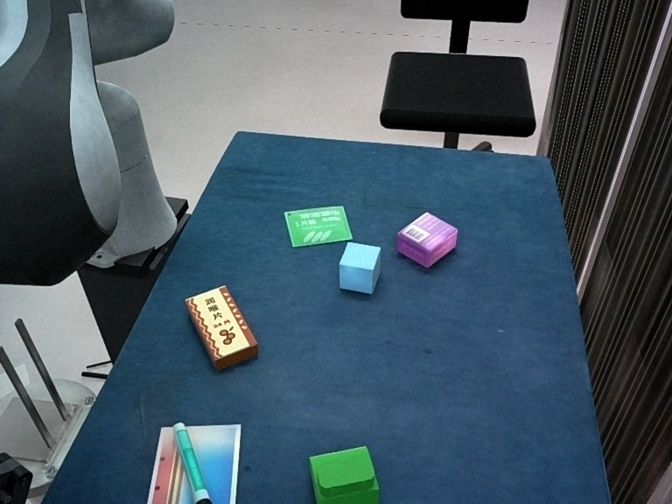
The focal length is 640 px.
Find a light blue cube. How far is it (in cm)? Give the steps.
Position in the image: (360, 268)
Opposite edges: (355, 291), (363, 245)
Span in the image = √((363 - 355)² + (291 - 245)²) = 47 px
Actual span ≈ 6.7 cm
Depth = focal length × actual span / span in the image = 640 × 6.7 / 47 = 91.2 cm
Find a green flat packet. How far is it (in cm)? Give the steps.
Position in the image: (297, 222)
Opposite edges: (288, 229), (347, 221)
Span in the image = √((347 - 288)² + (229 - 221)²) = 60 px
Actual span ≈ 9.6 cm
Depth = focal length × actual span / span in the image = 640 × 9.6 / 60 = 102.4 cm
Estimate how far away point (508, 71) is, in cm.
200.3
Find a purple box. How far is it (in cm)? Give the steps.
Position in the image: (431, 235)
Opposite edges: (405, 227), (448, 251)
Span in the image = √((448 - 405)² + (251 - 227)²) = 49 px
Actual span ≈ 7.5 cm
Depth = focal length × actual span / span in the image = 640 × 7.5 / 49 = 98.0 cm
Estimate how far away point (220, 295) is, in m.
0.89
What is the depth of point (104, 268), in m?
0.97
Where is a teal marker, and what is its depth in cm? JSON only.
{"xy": [197, 493], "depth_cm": 67.8}
